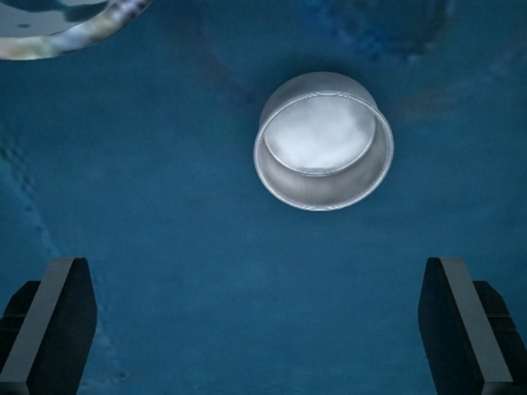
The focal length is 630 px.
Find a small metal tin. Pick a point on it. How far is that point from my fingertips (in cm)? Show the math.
Where the fingertips would meet: pixel (257, 277), depth ≈ 15.1 cm
Small metal tin: pixel (328, 155), depth ≈ 25.4 cm
Ahead = object depth − fingertip depth = 25.4 − 15.1 = 10.3 cm
Right of the fingertips ≈ 2.8 cm
Down from the fingertips ≈ -3.6 cm
Distance = √(ahead² + right² + down²) = √(10.3² + 2.8² + (-3.6)²) = 11.3 cm
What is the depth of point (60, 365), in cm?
12.5
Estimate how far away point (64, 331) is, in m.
0.13
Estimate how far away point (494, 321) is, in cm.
12.9
